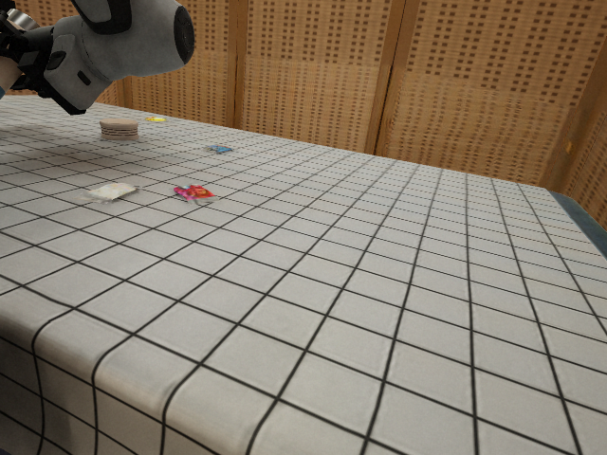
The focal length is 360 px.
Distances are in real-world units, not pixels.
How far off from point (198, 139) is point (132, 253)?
1.624 feet

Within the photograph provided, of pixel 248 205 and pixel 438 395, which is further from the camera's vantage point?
pixel 248 205

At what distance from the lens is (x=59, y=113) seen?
2.734 ft

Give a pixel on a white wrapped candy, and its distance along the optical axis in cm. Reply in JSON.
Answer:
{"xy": [114, 191], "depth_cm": 39.3}

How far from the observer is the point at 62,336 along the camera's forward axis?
20.0 centimetres

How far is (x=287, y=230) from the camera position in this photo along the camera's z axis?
366 mm

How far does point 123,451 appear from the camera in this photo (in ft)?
0.652

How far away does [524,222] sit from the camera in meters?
0.479

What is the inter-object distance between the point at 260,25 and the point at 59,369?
3.653ft

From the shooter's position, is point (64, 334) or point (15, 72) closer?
point (64, 334)

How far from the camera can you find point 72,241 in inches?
11.70

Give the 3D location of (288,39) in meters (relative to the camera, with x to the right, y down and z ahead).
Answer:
(-0.043, -0.556, 1.050)

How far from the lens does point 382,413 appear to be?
0.579ft

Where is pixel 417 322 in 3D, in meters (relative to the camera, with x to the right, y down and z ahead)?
(0.080, 0.066, 0.248)

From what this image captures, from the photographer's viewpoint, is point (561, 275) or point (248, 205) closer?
point (561, 275)

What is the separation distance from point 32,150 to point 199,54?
80.8cm

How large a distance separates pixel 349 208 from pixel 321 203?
3.6cm

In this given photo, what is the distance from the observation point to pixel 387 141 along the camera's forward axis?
1.027m
